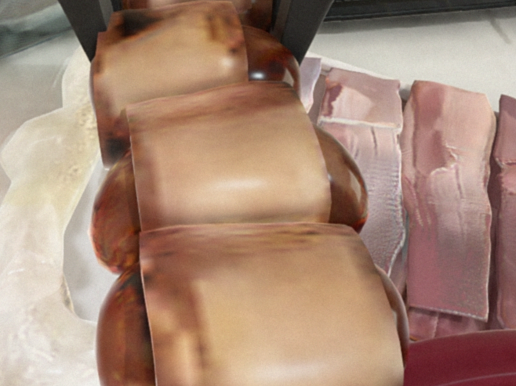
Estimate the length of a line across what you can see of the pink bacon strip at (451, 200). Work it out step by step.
Actual size ≈ 3.9 cm
Edge pixels: (403, 199), (489, 202)
Size in the image = √((489 - 403)² + (202 - 199)²) = 86 px
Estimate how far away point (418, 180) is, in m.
0.300
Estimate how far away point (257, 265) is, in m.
0.081
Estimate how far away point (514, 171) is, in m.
0.301
